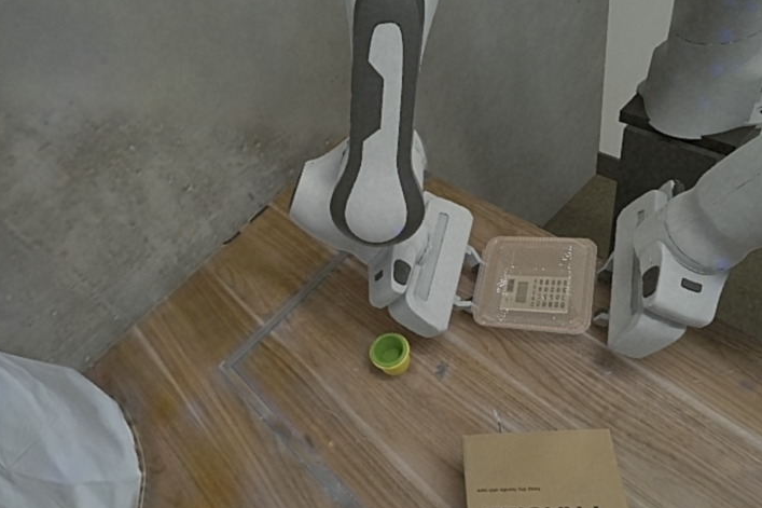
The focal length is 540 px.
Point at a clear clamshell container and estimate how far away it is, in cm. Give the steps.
Pixel: (538, 296)
Edge pixels: (477, 277), (593, 287)
Size in the image = √((593 - 477)² + (287 - 277)²) = 116 px
Actual size ≈ 14.5 cm
Distance = focal length × actual size / size in the image = 540 × 14.5 / 116 = 67.5 cm
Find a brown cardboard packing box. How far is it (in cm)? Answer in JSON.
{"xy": [565, 503], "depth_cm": 52.0}
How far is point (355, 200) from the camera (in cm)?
54.3
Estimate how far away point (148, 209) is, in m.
0.89
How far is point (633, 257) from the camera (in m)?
0.62
